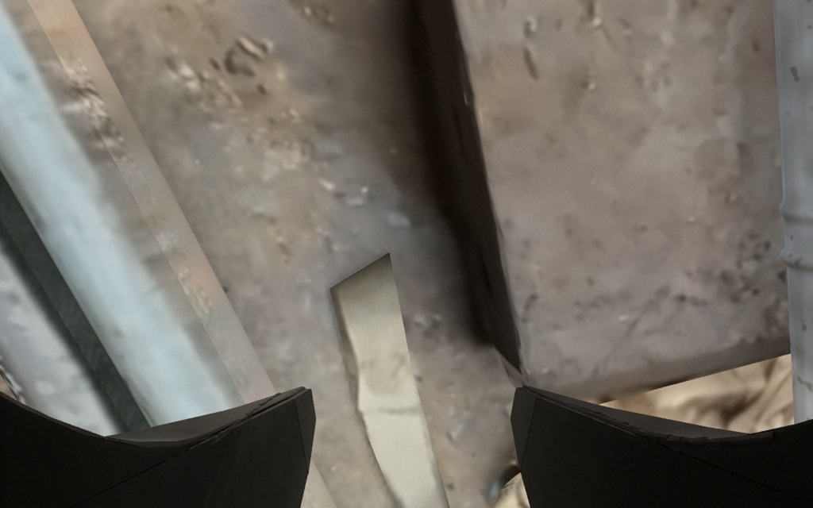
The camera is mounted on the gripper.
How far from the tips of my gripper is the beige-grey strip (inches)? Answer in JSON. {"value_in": 5.1}
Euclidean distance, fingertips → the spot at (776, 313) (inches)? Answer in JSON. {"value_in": 6.5}
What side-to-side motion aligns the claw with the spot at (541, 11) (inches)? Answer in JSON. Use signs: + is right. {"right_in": 1.7}
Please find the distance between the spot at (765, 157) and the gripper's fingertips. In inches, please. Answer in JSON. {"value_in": 6.4}
